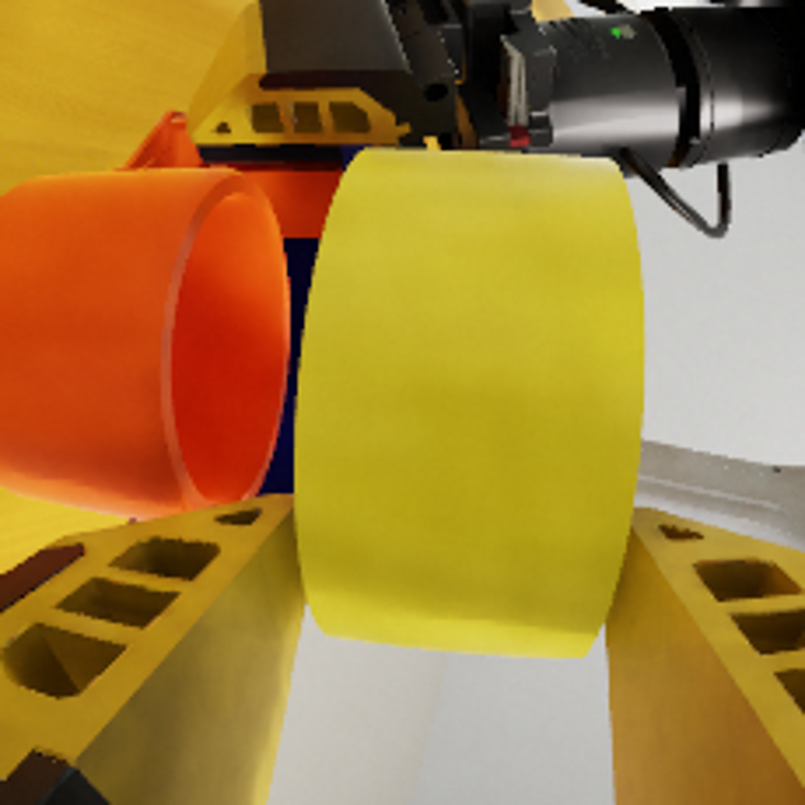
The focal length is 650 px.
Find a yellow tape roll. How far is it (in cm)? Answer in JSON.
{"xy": [530, 295], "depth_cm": 8.5}
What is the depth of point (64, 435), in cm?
10.0
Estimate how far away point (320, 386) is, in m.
0.085
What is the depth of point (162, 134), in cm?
17.9
